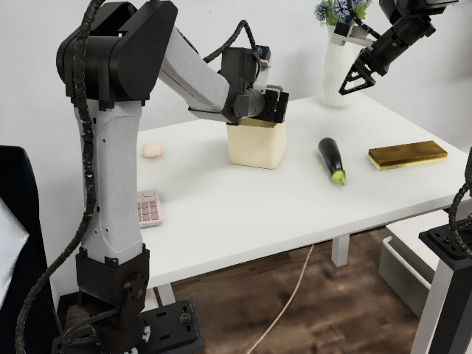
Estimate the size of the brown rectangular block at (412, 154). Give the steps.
Real size ≈ 16.4 cm
Opposite edges: (370, 160), (444, 150)
Apparent size = √((444 - 370)² + (160 - 150)²) = 75 px
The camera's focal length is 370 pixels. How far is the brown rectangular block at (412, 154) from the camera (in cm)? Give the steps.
Distance = focal length · real size / apparent size = 370 · 16.4 / 75 = 80.9 cm
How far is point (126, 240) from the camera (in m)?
0.454
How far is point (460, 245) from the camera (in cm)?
56.1
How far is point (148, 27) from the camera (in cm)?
39.7
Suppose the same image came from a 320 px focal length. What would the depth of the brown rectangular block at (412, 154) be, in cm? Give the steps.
Distance = focal length · real size / apparent size = 320 · 16.4 / 75 = 70.0 cm
